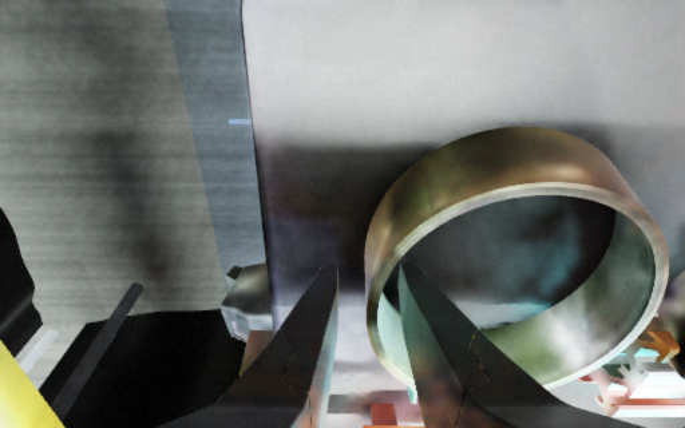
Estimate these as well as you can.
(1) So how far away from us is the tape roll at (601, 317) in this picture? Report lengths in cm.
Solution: Around 12.1 centimetres.
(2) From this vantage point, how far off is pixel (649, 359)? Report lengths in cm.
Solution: Around 13.1 centimetres.
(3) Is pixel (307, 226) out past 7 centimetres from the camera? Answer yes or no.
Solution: Yes.
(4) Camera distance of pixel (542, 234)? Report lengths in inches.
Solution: Around 4.7 inches.
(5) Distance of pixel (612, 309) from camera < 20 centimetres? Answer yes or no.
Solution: Yes.
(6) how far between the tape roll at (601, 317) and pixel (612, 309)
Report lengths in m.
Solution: Around 0.005 metres.
